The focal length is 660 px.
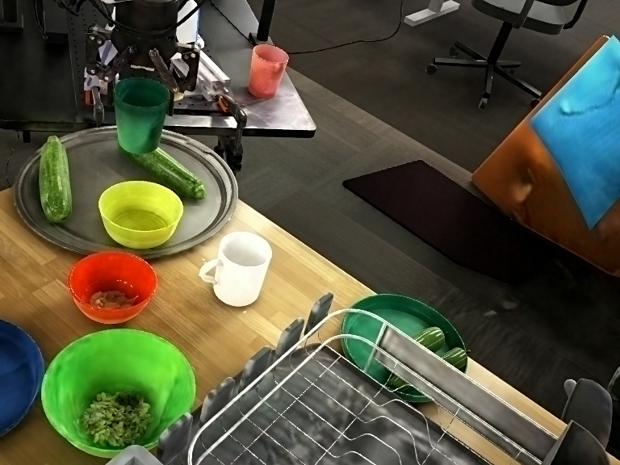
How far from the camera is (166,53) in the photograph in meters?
0.846

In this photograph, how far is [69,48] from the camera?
136.0cm

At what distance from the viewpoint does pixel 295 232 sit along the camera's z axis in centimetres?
229.3

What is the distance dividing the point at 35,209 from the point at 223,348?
359mm

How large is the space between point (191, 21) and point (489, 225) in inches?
65.28

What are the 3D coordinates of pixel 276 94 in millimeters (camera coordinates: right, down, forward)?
(-72, -294, 1419)

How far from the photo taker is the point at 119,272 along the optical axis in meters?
0.899

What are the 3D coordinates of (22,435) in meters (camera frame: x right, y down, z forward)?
(-0.313, 0.221, 0.721)

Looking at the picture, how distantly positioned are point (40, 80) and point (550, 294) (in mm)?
1843

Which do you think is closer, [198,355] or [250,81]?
[198,355]

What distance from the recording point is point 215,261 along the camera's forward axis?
88.9cm

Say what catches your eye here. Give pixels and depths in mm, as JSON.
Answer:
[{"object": "white cup", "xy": [238, 248], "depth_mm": 949}, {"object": "dark green cup", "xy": [146, 94], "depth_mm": 932}, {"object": "red bowl", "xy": [140, 282], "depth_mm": 895}, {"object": "green zucchini", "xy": [54, 176], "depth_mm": 984}, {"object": "yellow bowl", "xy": [158, 218], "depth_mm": 1028}, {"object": "gray dish rack", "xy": [500, 417], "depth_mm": 767}]

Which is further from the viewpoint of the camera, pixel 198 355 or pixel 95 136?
pixel 95 136

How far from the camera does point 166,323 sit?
0.885 metres

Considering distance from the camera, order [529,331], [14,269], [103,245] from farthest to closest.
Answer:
[529,331]
[103,245]
[14,269]

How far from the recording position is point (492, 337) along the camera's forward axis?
6.992ft

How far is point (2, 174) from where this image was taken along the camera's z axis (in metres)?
2.161

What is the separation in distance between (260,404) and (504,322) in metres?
1.642
